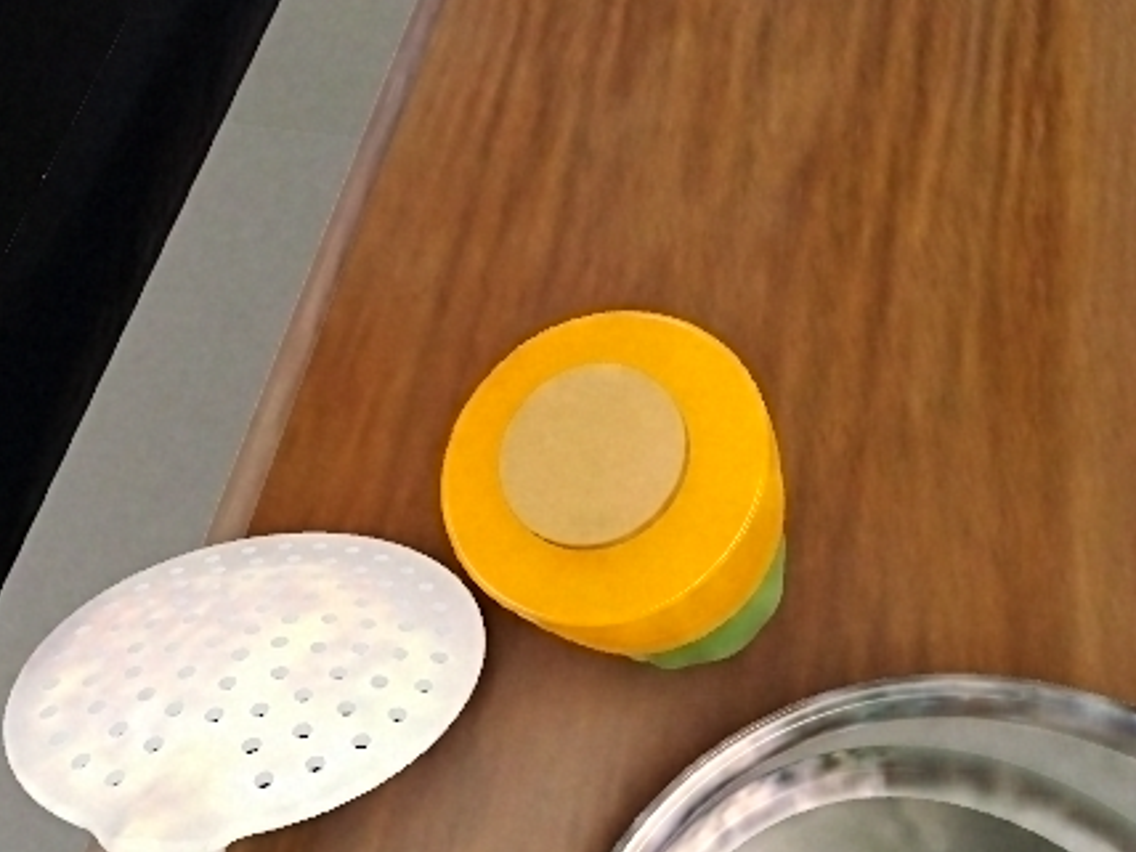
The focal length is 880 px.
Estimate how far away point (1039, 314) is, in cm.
14.6
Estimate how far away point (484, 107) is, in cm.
17.7
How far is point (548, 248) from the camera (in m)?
0.161
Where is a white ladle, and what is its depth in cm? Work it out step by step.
Location: (187, 625)
Opposite edges: (79, 825), (407, 547)
Size in the image = √((407 − 79)² + (825 − 547)²) = 430 px
Actual size ≈ 5.7 cm
Distance from the camera = focal length × actual size ÷ size in the image = 880 × 5.7 ÷ 430 = 11.7 cm
